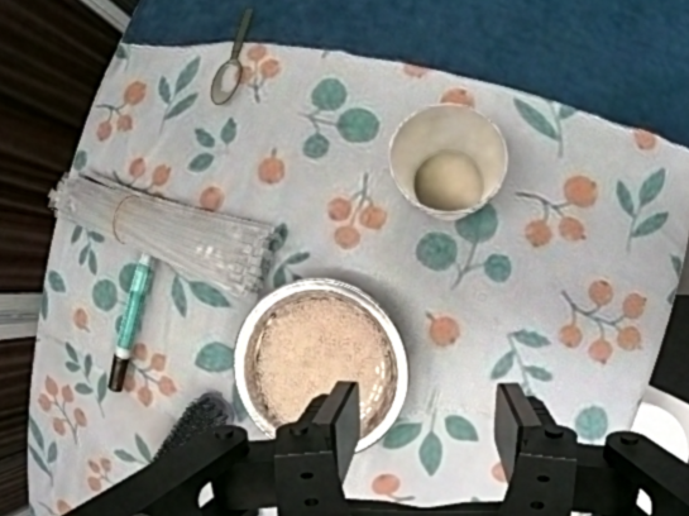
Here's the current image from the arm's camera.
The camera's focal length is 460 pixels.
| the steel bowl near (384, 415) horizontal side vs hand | left |
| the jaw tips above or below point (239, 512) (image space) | above |
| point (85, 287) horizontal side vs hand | left |
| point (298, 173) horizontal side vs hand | left |
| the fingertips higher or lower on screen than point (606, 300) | lower |
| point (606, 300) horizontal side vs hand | right |
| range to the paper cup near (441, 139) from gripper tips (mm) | 226 |
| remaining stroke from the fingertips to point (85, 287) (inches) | 8.7 |
